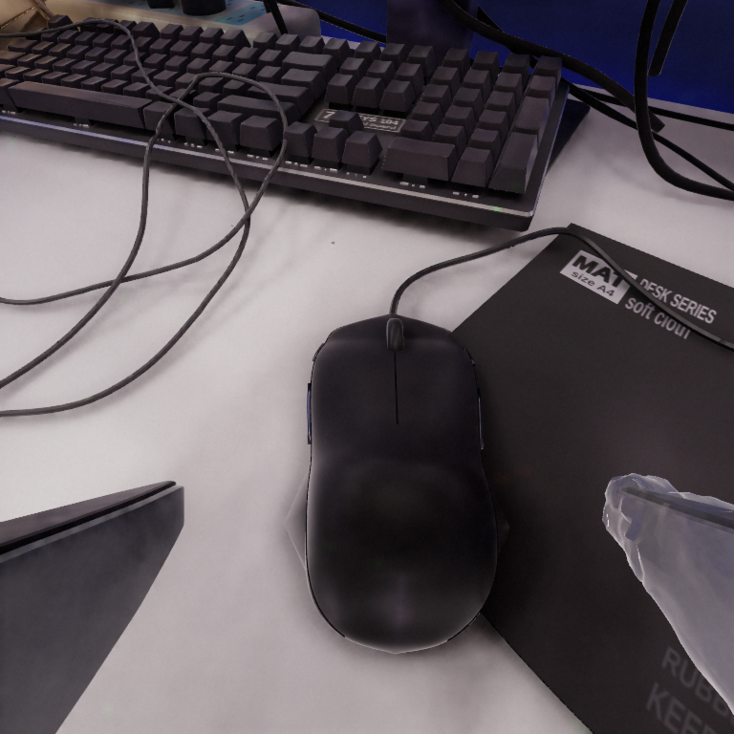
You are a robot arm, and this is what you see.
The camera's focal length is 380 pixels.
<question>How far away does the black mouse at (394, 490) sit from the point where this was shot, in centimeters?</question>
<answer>9.7cm</answer>
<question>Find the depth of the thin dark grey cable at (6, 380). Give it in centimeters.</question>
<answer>16.5cm</answer>
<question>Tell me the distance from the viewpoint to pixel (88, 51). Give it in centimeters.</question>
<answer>29.2cm</answer>
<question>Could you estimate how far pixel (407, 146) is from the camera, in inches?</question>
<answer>7.7in</answer>
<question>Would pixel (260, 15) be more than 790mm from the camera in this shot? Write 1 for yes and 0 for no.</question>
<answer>0</answer>
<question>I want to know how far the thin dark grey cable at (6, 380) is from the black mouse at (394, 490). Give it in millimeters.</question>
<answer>177mm</answer>
